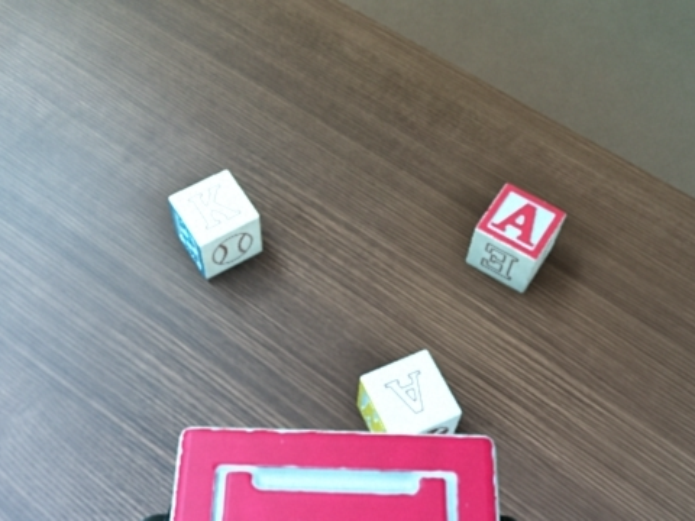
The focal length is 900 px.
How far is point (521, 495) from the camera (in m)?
0.364
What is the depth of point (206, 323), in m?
0.403
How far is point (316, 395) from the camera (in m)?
0.385
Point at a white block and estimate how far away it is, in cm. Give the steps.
Location: (230, 226)
Edge pixels: (197, 184), (237, 263)
Apparent span = sqrt((237 - 197)^2 + (263 - 184)^2) = 89 px
Physical span ≈ 4.1 cm
Distance = focal length * physical span / apparent span = 900 * 4.1 / 89 = 41.5 cm
